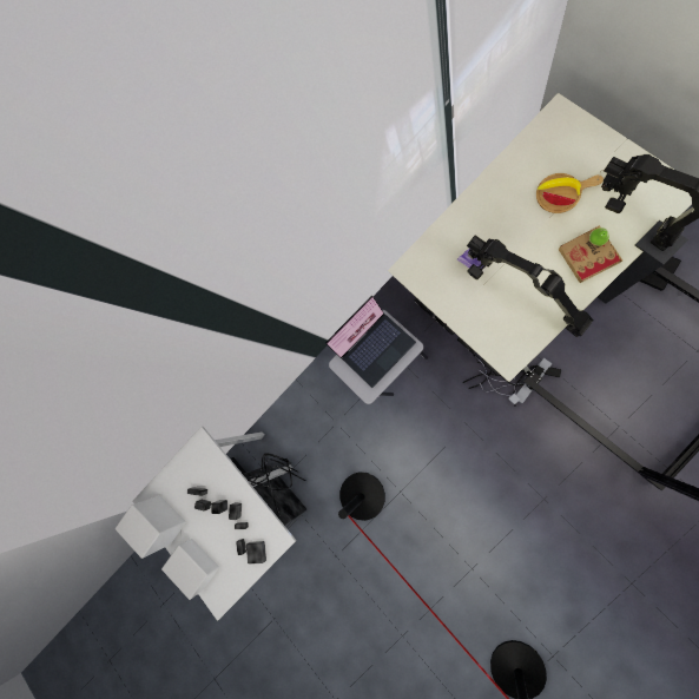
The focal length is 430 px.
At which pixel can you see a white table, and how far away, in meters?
(209, 485), 2.368 meters

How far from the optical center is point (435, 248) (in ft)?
6.802

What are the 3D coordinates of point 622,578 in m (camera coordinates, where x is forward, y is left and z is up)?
(2.394, -1.516, -1.264)

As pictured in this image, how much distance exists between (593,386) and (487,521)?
1.023 m

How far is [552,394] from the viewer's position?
2.585 m

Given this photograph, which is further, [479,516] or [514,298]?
[479,516]

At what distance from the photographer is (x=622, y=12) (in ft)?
5.811

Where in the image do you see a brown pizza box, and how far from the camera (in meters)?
(586, 263), 1.849 meters

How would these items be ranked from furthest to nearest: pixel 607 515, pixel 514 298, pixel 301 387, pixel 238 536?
pixel 301 387 > pixel 607 515 > pixel 238 536 > pixel 514 298

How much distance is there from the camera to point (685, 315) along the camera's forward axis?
2444mm

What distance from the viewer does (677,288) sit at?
2376 mm

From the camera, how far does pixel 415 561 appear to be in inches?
105.91

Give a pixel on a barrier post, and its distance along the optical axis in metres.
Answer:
(369, 498), 2.770 metres

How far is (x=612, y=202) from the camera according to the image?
1.637m

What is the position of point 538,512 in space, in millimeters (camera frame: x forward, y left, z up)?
(2539, -1110, -953)

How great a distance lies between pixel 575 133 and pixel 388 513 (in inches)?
91.61

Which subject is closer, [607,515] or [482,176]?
[482,176]

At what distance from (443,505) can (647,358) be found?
146.9cm

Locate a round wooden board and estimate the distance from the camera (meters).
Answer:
(568,191), 1.930 meters

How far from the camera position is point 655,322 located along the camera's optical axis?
2.480 meters

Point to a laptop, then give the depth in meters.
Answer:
(381, 342), 2.215 meters

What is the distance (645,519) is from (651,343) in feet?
3.230
